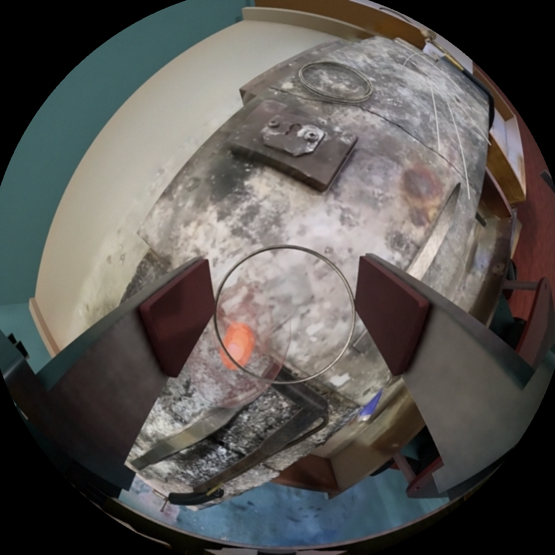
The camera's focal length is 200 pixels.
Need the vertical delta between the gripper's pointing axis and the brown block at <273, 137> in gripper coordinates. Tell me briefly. Moving 72 mm up aligns it.
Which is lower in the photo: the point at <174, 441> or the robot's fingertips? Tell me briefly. In the photo, the point at <174, 441> appears lower than the robot's fingertips.
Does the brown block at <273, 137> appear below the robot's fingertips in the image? No.
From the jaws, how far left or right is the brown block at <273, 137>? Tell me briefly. My estimate is 6 mm to the left.
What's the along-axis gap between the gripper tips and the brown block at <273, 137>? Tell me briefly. 45 mm ahead.
